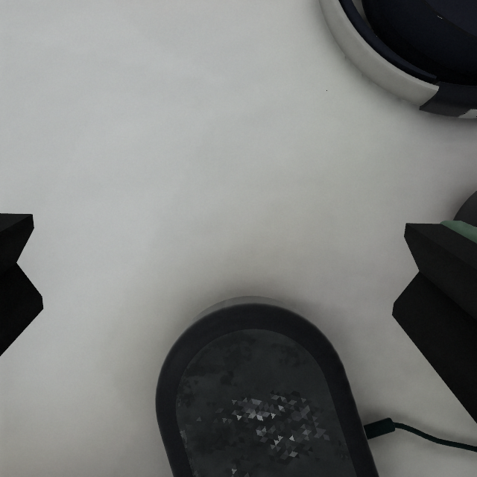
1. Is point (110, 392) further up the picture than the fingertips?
Nope.
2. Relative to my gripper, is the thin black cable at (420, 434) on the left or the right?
Right, judging by the image.
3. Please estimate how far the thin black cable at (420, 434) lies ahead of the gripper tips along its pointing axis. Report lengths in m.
The thin black cable at (420, 434) is 0.076 m ahead.
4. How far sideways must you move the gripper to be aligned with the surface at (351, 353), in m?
From here, 0.067 m right.
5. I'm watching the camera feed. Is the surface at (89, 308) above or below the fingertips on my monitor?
In the photo, the surface at (89, 308) is below the fingertips.
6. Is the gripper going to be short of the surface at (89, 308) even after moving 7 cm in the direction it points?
Yep
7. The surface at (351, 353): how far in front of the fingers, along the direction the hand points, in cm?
Estimated 9.9 cm.
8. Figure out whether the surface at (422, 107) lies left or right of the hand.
Easy: right.
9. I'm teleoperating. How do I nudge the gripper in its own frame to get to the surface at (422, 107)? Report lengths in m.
The fingertips will meet the surface at (422, 107) after a gripper-frame move of 0.105 m right, 0.032 m up and 0.136 m forward.
